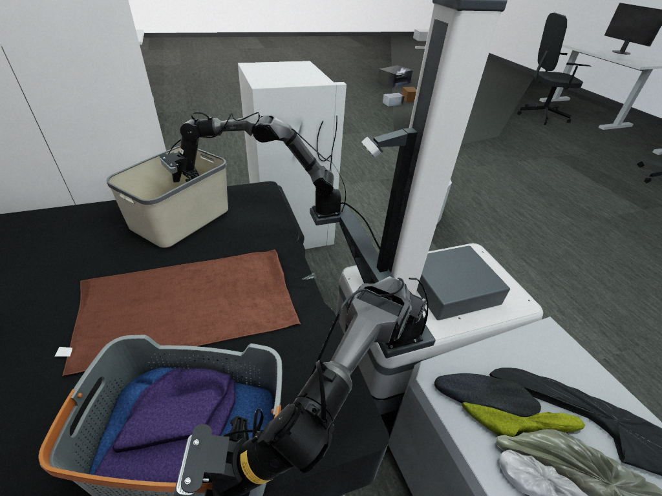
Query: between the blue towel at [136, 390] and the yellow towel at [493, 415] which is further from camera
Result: Measured from the camera, the farther of the blue towel at [136, 390] and the yellow towel at [493, 415] is the yellow towel.
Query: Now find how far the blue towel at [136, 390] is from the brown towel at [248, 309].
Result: Straight-line distance, the brown towel at [248, 309] to the blue towel at [136, 390]: 37.3 cm.
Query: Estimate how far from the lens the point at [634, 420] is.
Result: In this image, the depth of the point at [634, 420] is roughly 104.6 cm.
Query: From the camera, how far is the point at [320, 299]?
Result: The point at [320, 299] sits 113.1 cm from the camera.
